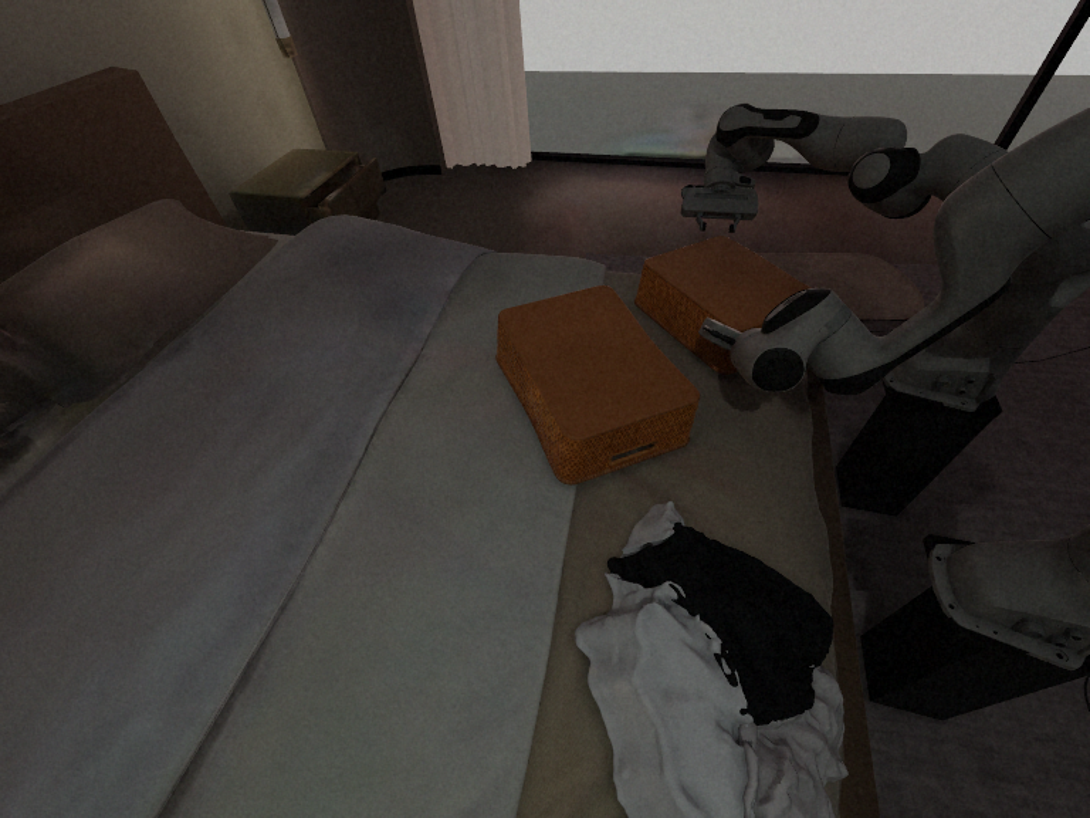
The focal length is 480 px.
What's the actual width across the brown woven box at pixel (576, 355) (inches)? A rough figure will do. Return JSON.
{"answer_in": 12}
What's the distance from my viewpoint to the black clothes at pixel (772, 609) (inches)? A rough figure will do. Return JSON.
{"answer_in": 27}
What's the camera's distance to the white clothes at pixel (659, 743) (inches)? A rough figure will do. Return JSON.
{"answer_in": 22}
